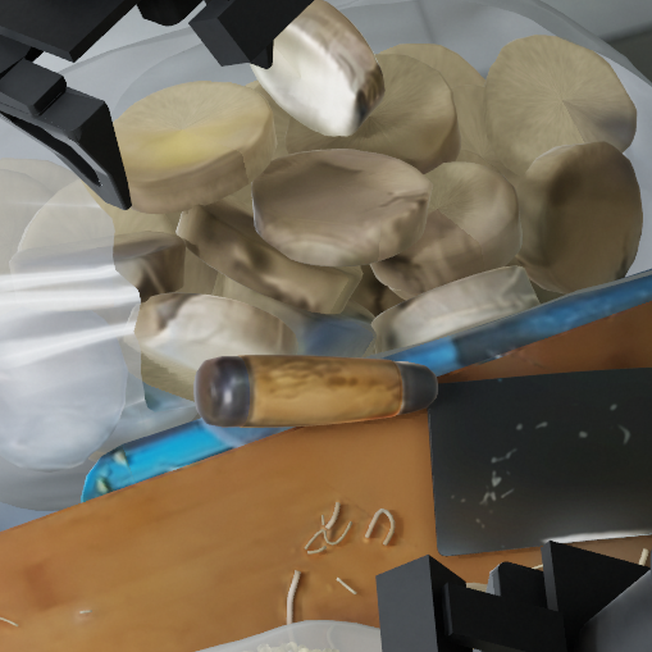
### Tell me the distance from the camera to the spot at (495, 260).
Roughly 191 centimetres

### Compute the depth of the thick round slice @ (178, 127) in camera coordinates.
Roughly 194 centimetres

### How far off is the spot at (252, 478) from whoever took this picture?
Roughly 176 centimetres

